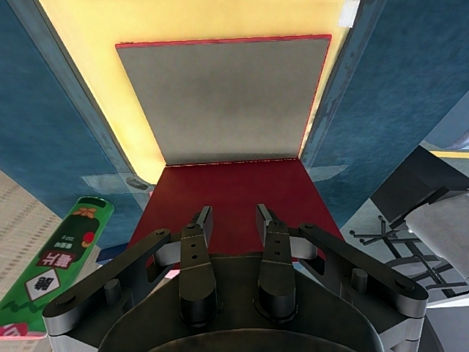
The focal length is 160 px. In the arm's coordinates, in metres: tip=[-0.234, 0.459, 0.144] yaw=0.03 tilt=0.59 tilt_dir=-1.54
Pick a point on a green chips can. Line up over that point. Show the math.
Green chips can: pixel (66, 254)
Spot straight below the gripper: (231, 140)
Error right in the image ~ -0.268 m
Error up in the image ~ -0.133 m
Image right, in the arm's axes = (cos(yaw), sin(yaw)) = (cos(0.03), sin(0.03)) = (1.000, 0.030)
Image up, in the arm's axes = (-sin(yaw), cos(yaw)) = (-0.030, 1.000)
Move = error right * image right + error up * image up = -0.268 * (1.000, 0.030) + (-0.133) * (-0.030, 1.000) = (-0.264, -0.141) m
New position = tip + move = (-0.234, 0.459) + (-0.264, -0.141) = (-0.498, 0.318) m
Length of the move = sqrt((-0.264)**2 + (-0.141)**2) = 0.299 m
Lined up before moving (within 0.02 m)? 0.299 >= 0.02, so no
